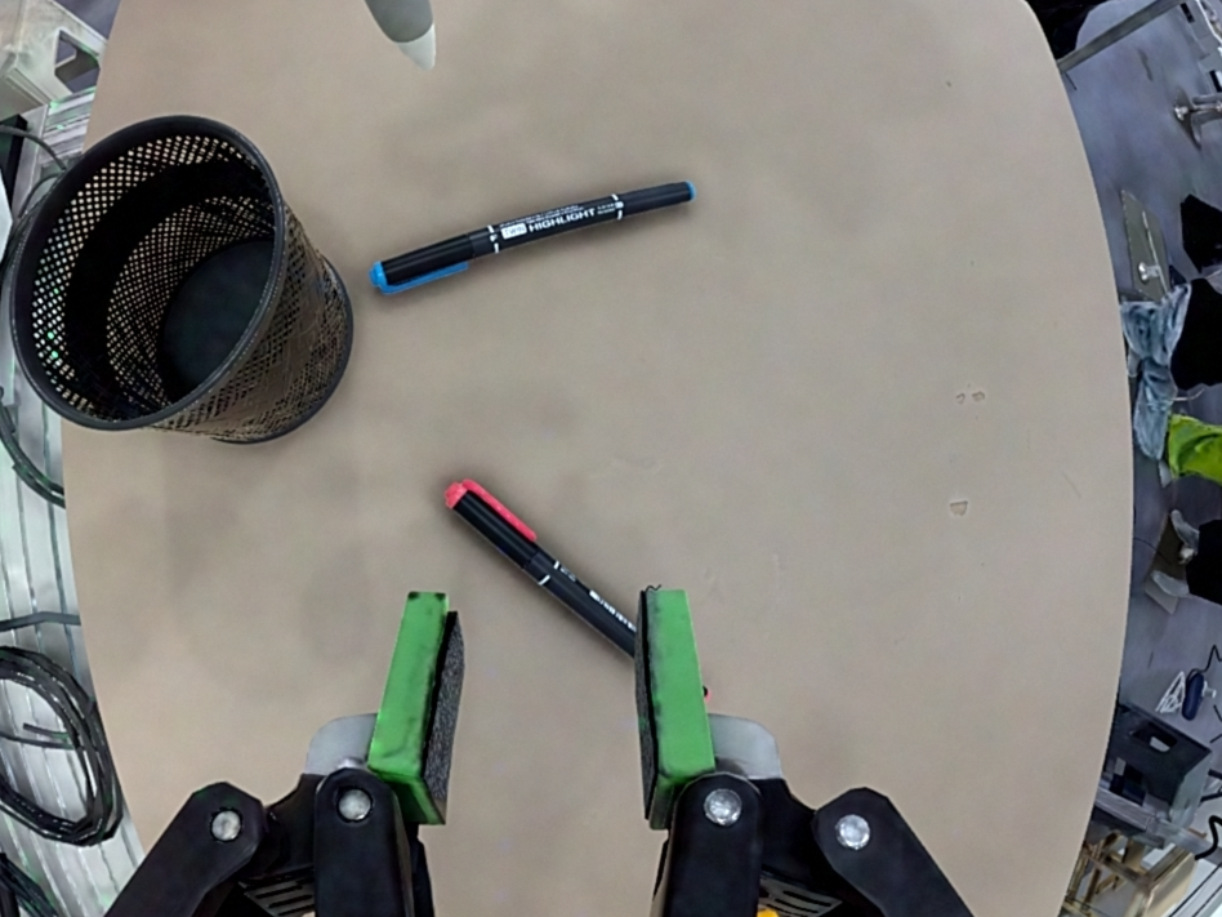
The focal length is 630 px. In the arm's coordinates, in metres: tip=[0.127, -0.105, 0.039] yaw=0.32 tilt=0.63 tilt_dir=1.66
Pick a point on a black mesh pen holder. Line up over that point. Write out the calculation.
Black mesh pen holder: pixel (244, 306)
Where the gripper would land: (508, 552)
Error right in the image ≈ -0.103 m
Error up in the image ≈ 0.094 m
Image right, in the arm's axes = (cos(yaw), sin(yaw)) = (cos(0.32), sin(0.32)) = (0.949, 0.315)
Image up, in the arm's axes = (-sin(yaw), cos(yaw)) = (-0.315, 0.949)
Move = error right × image right + error up × image up = -0.103 × (0.949, 0.315) + 0.094 × (-0.315, 0.949) = (-0.127, 0.057) m
Goal = tip + move = (0.127, -0.105) + (-0.127, 0.057) = (0.000, -0.048) m
Distance to move = √((-0.127)² + 0.057²) = 0.139 m
Lined up before moving (within 0.02 m)? 0.139 ≥ 0.02, so no
